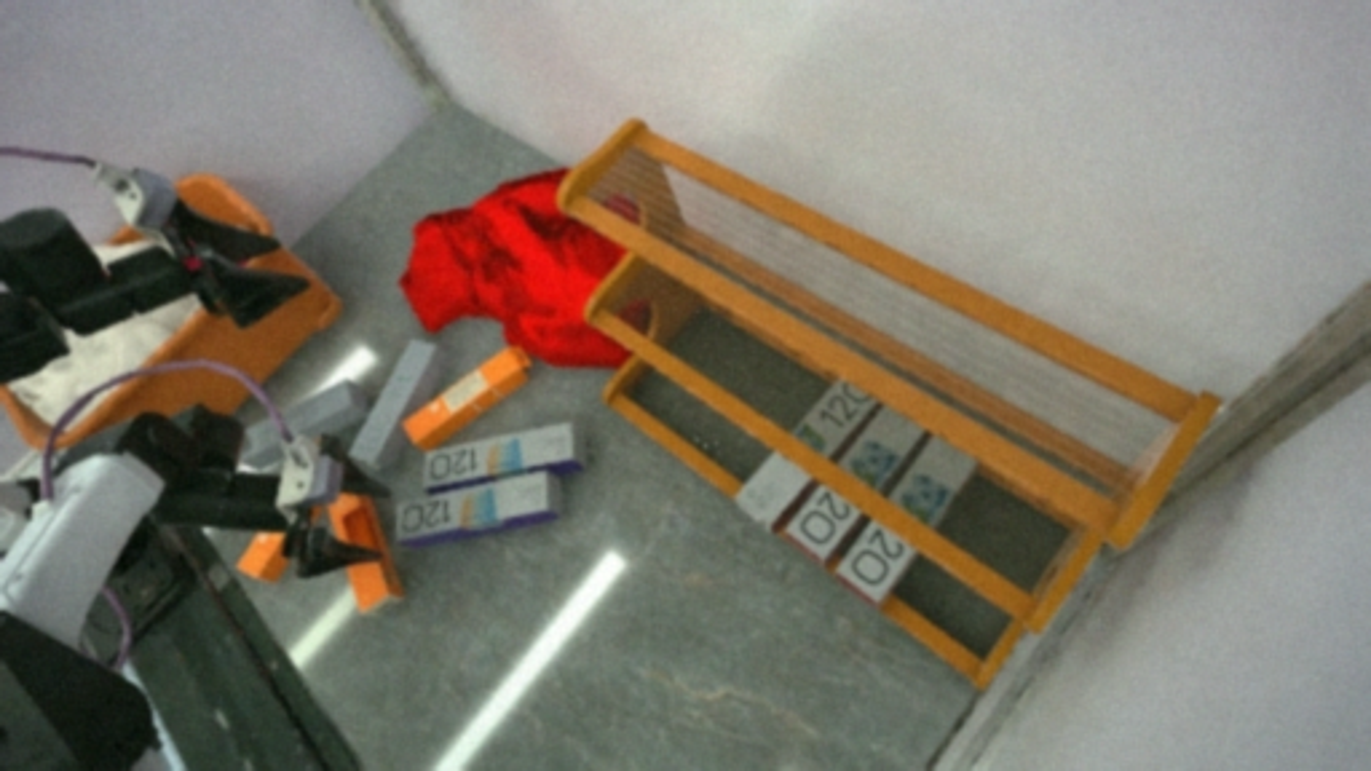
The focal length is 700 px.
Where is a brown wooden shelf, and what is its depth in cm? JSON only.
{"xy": [868, 352], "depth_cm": 48.2}
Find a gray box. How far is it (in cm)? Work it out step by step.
Pixel: (392, 440)
Opposite edges: (368, 465), (434, 345)
Span in the image = √((434 - 368)² + (465 - 345)²) = 137 px
Real span ≈ 17.0 cm
Depth = focal length × real span / span in the image = 700 × 17.0 / 137 = 86.9 cm
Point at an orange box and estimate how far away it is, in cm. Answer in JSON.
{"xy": [429, 424], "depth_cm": 86.7}
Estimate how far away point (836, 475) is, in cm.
58.5
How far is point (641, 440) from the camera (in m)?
0.822
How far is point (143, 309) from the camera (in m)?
0.710
